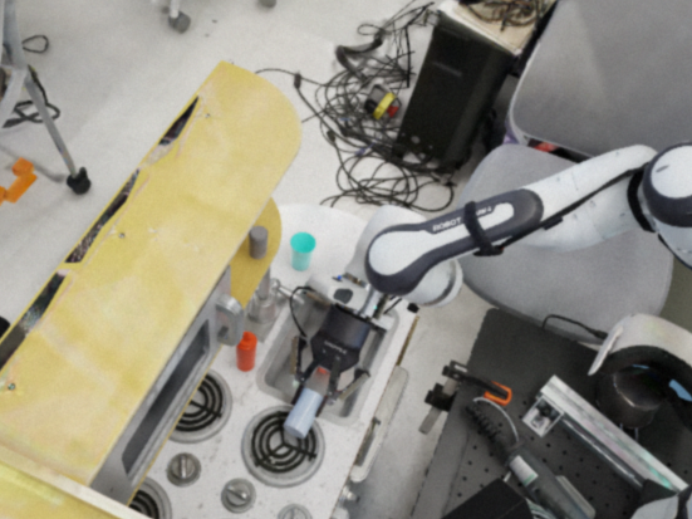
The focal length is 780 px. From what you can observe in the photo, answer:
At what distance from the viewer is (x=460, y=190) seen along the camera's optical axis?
2347mm

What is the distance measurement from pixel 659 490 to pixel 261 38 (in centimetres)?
200.4

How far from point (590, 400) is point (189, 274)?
670mm

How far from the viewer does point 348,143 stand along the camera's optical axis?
2383 mm

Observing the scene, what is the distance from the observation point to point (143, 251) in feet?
3.06

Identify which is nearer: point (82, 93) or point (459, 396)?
point (459, 396)

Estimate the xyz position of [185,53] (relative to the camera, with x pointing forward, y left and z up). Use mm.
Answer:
(2534, 527, 676)

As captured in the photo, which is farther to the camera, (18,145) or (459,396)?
(18,145)

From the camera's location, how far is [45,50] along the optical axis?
2.46 m

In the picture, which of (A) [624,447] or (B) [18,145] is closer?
(A) [624,447]

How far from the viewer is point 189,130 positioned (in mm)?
1049

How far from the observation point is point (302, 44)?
8.617 feet

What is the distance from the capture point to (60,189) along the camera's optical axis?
2.17 meters

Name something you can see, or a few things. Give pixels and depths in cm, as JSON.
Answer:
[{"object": "light blue cup", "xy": [303, 424], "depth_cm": 120.0}, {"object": "red squeeze bottle", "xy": [248, 353], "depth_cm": 126.0}]

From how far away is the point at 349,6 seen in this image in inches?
109.01

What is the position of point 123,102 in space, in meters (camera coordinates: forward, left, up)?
(2.381, 0.685, 0.484)

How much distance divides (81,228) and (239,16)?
3.288ft

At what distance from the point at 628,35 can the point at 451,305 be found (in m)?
0.84
